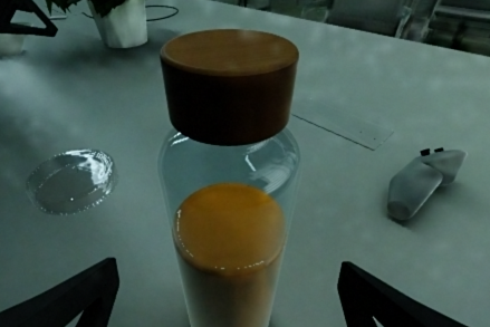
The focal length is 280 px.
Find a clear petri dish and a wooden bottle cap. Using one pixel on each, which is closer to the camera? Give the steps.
Clear petri dish: at (80, 186), depth ≈ 33.4 cm
Wooden bottle cap: at (237, 82), depth ≈ 8.1 cm
Compare the depths: 8.1 < 33.4
Closer to the camera: wooden bottle cap
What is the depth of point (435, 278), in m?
0.269
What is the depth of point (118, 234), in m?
0.309
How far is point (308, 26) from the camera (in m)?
0.992
